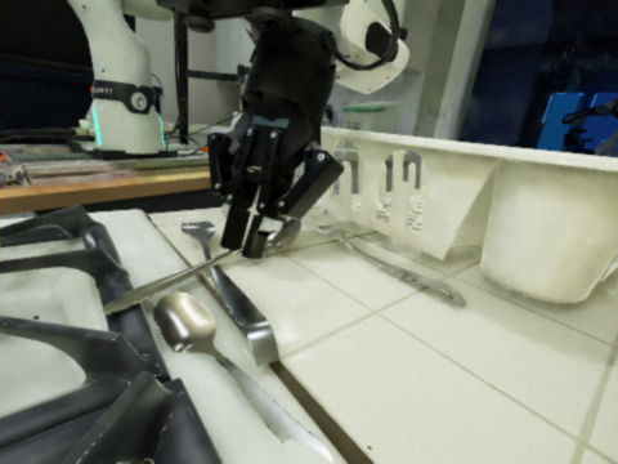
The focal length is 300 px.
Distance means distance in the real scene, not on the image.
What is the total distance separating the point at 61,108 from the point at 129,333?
90.9 cm

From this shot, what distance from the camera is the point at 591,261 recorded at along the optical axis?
0.220m

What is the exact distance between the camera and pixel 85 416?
0.384 ft

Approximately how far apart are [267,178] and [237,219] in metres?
0.051

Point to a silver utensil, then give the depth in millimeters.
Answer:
[336,233], 313 millimeters

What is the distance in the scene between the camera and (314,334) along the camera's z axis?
0.180 meters

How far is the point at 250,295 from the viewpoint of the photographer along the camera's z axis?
21.1 centimetres

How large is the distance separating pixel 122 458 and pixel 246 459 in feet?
0.148

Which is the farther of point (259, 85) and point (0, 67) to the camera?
point (0, 67)

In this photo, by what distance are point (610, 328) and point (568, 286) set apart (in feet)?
0.133

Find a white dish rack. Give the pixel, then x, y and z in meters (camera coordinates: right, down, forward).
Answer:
(577,239), at (0.183, 0.005, 0.215)

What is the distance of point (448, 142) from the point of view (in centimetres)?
24.6

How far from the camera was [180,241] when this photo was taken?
28.4 centimetres

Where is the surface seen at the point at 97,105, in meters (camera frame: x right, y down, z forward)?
(-0.449, -0.267, 0.624)

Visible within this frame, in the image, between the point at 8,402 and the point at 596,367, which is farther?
the point at 596,367

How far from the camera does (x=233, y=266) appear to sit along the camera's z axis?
25.0cm

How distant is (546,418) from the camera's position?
0.475 feet

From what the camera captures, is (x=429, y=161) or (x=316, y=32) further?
(x=429, y=161)

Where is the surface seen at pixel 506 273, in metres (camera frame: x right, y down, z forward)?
(0.158, 0.034, 0.251)
